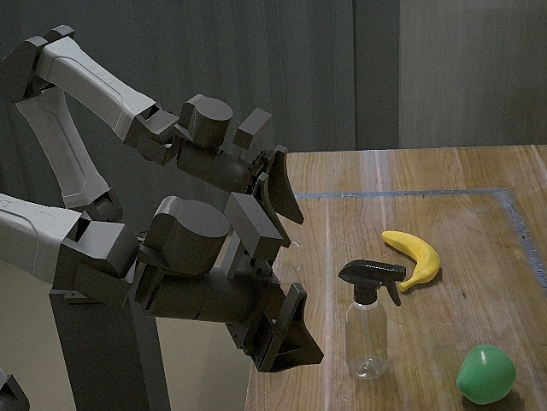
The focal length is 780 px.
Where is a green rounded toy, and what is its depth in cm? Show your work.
Location: (483, 372)
Opposite edges: (470, 399), (503, 351)
Apparent span = sqrt((503 - 470)**2 + (399 - 351)**2) = 58 px
Actual span ~ 7.7 cm
Distance = focal length * actual span / apparent span = 780 * 7.7 / 58 = 103.6 cm
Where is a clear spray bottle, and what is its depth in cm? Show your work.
Location: (360, 348)
Opposite edges: (345, 339), (387, 339)
Apparent span = 387 - 345 = 42 px
Actual span ~ 5.8 cm
Distance = focal length * actual span / apparent span = 780 * 5.8 / 42 = 107.7 cm
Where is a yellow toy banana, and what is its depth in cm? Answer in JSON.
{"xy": [426, 254], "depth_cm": 131.8}
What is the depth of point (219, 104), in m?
1.15
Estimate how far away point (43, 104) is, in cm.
124.9
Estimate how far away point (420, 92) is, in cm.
295.8
